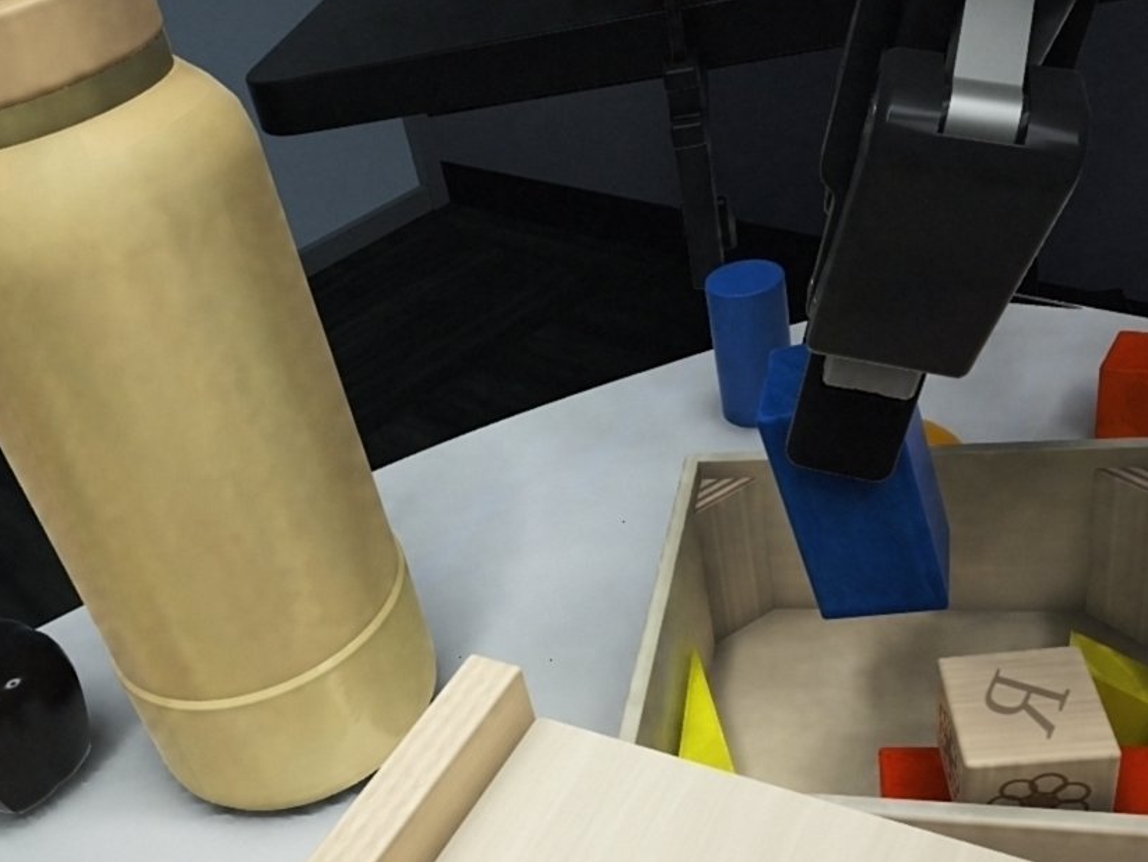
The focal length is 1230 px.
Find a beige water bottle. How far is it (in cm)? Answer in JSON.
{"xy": [81, 257], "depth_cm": 27.2}
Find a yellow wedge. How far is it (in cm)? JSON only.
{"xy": [705, 732], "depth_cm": 31.9}
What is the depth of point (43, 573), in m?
1.95
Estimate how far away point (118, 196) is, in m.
0.27
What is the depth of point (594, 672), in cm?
39.3
